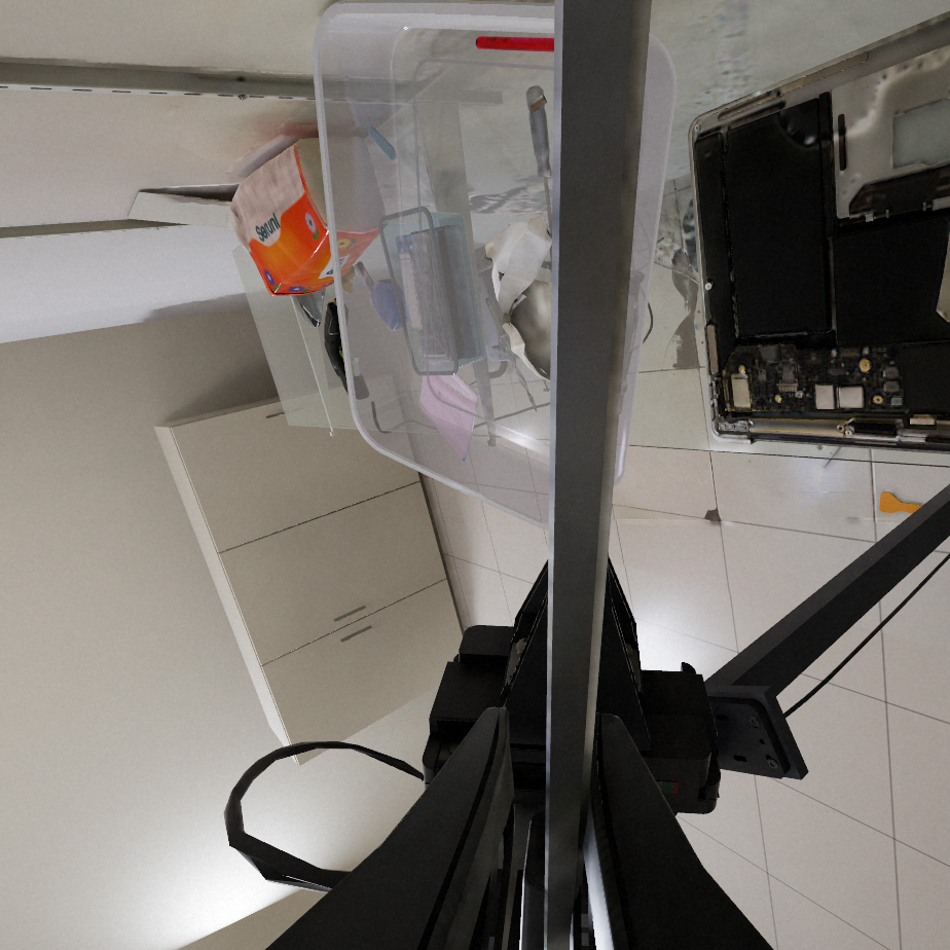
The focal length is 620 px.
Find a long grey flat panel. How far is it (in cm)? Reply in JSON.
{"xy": [584, 80], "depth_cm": 3.0}
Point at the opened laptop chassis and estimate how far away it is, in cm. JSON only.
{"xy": [940, 389], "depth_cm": 33.3}
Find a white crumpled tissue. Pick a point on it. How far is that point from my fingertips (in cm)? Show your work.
Where the fingertips would meet: pixel (545, 749), depth ≈ 9.2 cm
White crumpled tissue: pixel (515, 263), depth ≈ 49.7 cm
Forward = object depth - fingertip depth = 49.7 - 9.2 = 40.5 cm
Right of the fingertips ≈ -3.1 cm
Down from the fingertips ≈ -22.1 cm
Total distance = √(forward² + right² + down²) = √(40.5² + (-3.1)² + (-22.1)²) = 46.2 cm
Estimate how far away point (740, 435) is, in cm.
44.0
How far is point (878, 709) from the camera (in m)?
1.467
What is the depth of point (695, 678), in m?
0.244
